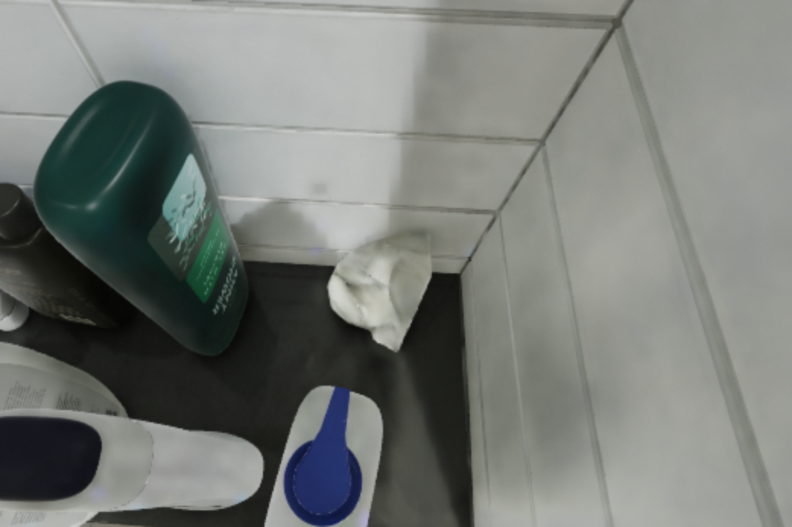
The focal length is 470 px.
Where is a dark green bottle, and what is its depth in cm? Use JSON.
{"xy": [143, 211], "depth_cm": 20.2}
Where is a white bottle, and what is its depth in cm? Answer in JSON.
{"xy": [195, 474], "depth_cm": 18.9}
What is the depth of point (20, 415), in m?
0.154
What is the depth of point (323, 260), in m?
0.409
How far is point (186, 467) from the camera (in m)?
0.185
